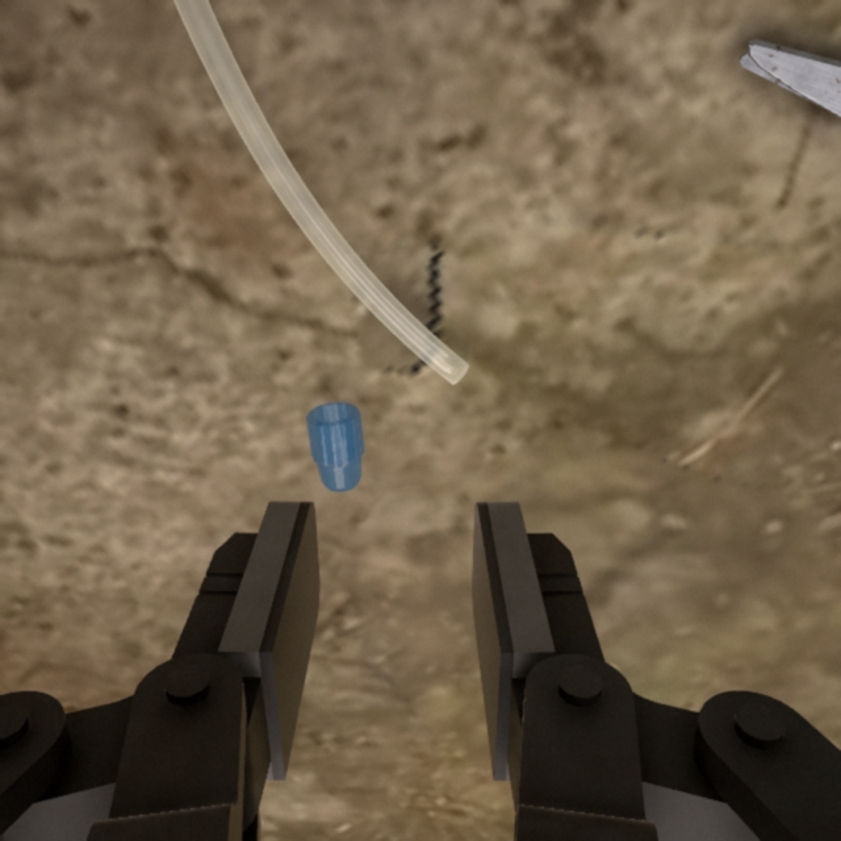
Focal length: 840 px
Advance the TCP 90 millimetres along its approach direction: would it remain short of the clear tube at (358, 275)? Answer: No
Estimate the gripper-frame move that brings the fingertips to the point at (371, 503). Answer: Left by 7 millimetres, down by 22 millimetres, forward by 55 millimetres
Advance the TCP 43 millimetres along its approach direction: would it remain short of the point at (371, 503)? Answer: Yes
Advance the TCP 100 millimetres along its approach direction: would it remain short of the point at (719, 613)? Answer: No
